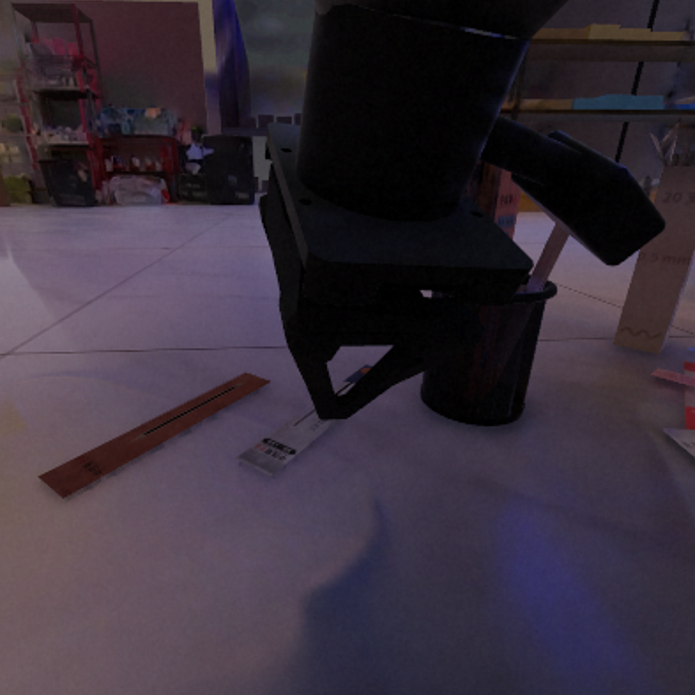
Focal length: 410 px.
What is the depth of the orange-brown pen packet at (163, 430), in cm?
30.6
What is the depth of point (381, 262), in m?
0.101
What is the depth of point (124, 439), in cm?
29.0
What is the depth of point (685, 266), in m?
0.404
